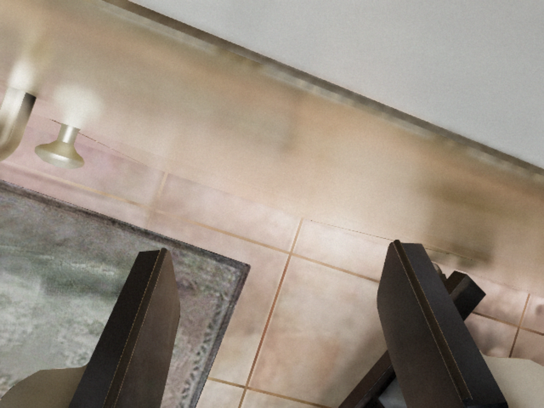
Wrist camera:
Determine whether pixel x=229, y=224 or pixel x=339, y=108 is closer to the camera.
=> pixel x=339, y=108
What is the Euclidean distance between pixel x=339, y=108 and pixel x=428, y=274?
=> approx. 4.2 centimeters
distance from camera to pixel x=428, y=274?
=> approx. 7.3 centimeters
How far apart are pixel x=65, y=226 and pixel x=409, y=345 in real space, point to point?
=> approx. 91.8 centimeters
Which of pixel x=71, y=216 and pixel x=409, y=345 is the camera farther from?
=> pixel x=71, y=216
